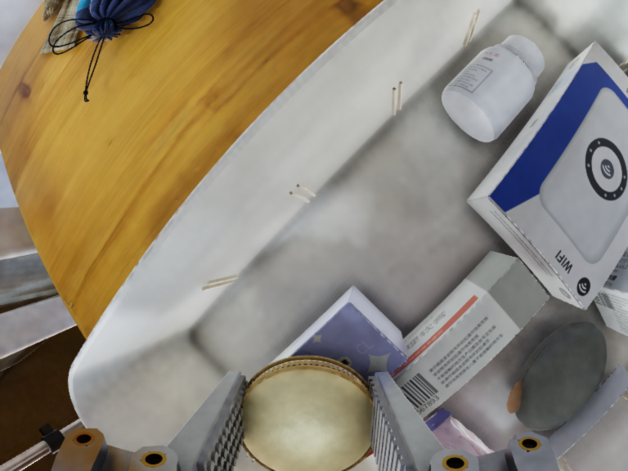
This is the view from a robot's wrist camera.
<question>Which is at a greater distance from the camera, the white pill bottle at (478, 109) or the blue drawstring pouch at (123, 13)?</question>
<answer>the blue drawstring pouch</answer>
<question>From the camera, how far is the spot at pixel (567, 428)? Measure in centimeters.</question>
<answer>11.4 cm</answer>
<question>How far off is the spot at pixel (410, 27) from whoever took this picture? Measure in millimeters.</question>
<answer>82 mm</answer>
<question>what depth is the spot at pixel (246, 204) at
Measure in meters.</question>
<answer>0.103 m</answer>
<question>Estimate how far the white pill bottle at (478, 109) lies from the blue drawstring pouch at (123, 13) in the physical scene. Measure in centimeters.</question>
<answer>22.6 cm</answer>
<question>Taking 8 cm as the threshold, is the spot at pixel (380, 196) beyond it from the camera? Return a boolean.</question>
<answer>true</answer>
